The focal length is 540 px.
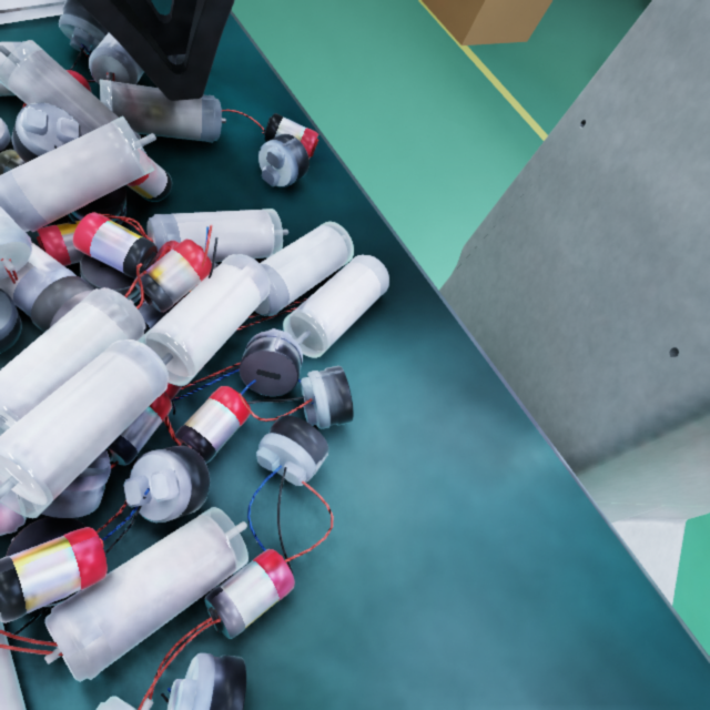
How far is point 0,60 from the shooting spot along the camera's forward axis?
0.728ft

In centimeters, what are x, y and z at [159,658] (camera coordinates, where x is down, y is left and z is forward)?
(8.8, 5.7, 15.7)

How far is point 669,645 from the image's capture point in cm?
21.6

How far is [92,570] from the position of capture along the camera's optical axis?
13.9 centimetres

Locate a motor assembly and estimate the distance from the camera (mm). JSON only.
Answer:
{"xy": [277, 165], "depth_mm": 251}

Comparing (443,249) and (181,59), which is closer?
(181,59)

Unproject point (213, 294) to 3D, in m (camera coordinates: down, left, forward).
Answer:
(-0.020, 0.048, 0.183)

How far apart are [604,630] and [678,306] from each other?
0.422ft

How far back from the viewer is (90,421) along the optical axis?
141mm

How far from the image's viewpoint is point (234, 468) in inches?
7.55

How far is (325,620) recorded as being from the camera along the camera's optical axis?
17.7 cm

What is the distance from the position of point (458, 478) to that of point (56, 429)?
0.15m

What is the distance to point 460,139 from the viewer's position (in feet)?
5.61

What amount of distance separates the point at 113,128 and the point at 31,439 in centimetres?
11.7

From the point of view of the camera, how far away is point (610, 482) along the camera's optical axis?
277 millimetres

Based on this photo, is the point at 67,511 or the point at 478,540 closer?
the point at 67,511

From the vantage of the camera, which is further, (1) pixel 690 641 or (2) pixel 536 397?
(2) pixel 536 397

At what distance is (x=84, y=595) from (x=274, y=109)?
0.25 meters
